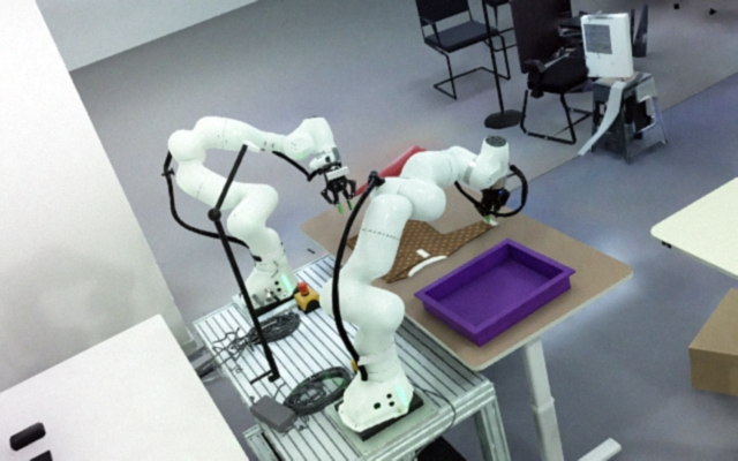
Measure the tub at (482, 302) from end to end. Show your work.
True size ≈ 38.1 cm
Opposite edges: (443, 322), (550, 258)
Size in pixels = √((550 − 443)² + (322 − 258)²) = 125 px
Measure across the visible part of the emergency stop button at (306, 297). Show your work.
True size ≈ 11.1 cm
Opposite edges: (299, 283), (312, 310)
Size in pixels = √((312 − 299)² + (310 − 283)²) = 30 px
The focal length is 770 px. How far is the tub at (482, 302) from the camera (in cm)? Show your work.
Distance = focal length × true size / size in pixels = 770 × 38.1 / 125 = 234.7 cm
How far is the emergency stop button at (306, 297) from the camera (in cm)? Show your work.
Distance = focal length × true size / size in pixels = 770 × 11.1 / 30 = 284.9 cm
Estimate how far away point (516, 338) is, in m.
2.132
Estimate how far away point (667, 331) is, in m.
3.270
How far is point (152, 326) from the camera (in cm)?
286.0
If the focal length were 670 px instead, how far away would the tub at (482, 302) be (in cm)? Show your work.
Distance = focal length × true size / size in pixels = 670 × 38.1 / 125 = 204.2 cm
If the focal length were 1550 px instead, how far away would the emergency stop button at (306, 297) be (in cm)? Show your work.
Distance = focal length × true size / size in pixels = 1550 × 11.1 / 30 = 573.5 cm
